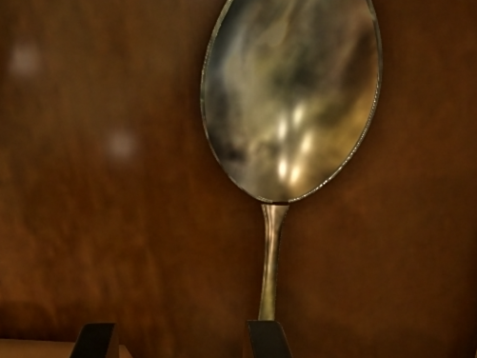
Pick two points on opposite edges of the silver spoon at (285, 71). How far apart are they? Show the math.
True size ≈ 4.5 cm
Endpoints: (201, 71), (381, 71)
Apparent size = 381 − 201 = 180 px
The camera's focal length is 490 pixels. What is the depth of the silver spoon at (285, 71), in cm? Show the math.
Distance = focal length × true size / apparent size = 490 × 4.5 / 180 = 12.2 cm
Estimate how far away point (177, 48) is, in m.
0.131
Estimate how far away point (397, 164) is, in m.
0.140
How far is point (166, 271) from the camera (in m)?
0.149
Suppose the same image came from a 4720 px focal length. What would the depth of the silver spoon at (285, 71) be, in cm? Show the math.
Distance = focal length × true size / apparent size = 4720 × 4.5 / 180 = 118.0 cm
